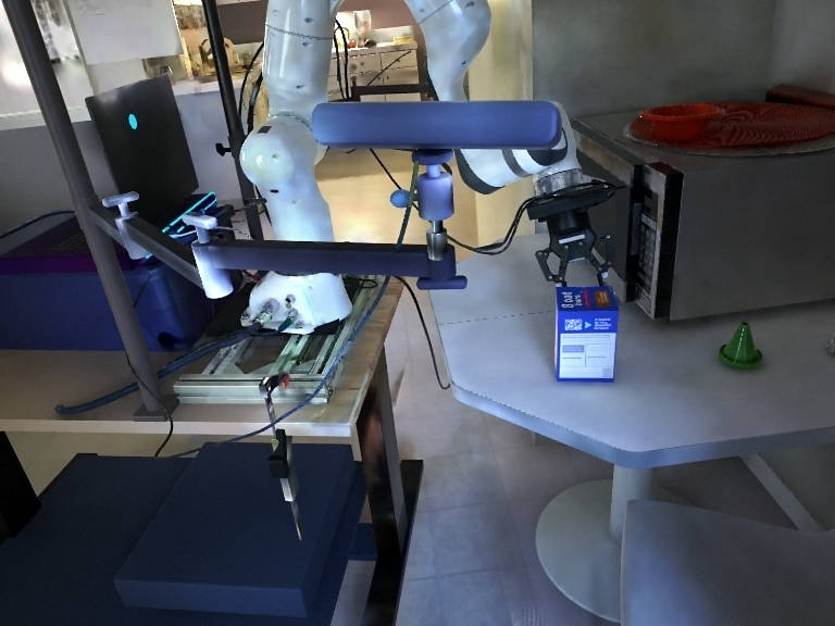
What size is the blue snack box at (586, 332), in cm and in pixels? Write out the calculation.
True span ≈ 16.0 cm
Edge pixels: (585, 381), (587, 287)
Apparent span = sqrt((587 - 585)^2 + (381 - 287)^2) = 94 px
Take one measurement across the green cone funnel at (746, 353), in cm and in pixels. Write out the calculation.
True span ≈ 6.3 cm
Edge pixels: (730, 339), (760, 365)
Apparent span = sqrt((760 - 730)^2 + (365 - 339)^2) = 40 px
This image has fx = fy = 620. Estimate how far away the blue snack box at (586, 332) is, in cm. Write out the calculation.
Distance from the camera = focal length * true span / apparent span = 620 * 16.0 / 94 = 105.5 cm
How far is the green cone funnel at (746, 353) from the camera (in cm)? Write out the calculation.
Distance from the camera = focal length * true span / apparent span = 620 * 6.3 / 40 = 97.7 cm
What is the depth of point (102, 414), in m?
1.078
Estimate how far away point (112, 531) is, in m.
1.633
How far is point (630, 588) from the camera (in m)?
0.968
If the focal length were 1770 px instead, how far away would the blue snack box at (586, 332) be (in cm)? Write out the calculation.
Distance from the camera = focal length * true span / apparent span = 1770 * 16.0 / 94 = 301.3 cm
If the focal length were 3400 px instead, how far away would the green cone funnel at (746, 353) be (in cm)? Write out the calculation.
Distance from the camera = focal length * true span / apparent span = 3400 * 6.3 / 40 = 535.5 cm
